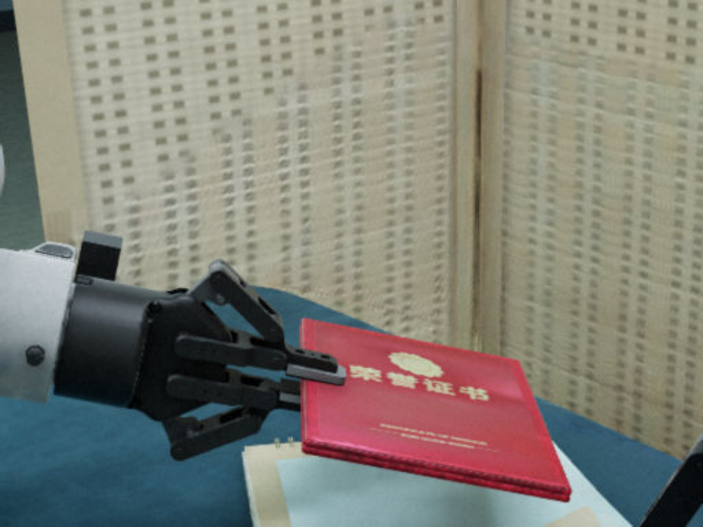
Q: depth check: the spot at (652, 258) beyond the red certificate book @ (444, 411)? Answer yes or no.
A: Yes
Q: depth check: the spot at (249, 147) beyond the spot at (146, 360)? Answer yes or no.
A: Yes
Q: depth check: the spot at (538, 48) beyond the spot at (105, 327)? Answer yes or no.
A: Yes
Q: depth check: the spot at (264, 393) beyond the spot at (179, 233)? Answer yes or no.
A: No
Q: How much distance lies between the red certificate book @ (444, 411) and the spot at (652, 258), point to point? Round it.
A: The 3D distance between the red certificate book @ (444, 411) and the spot at (652, 258) comes to 2 ft.
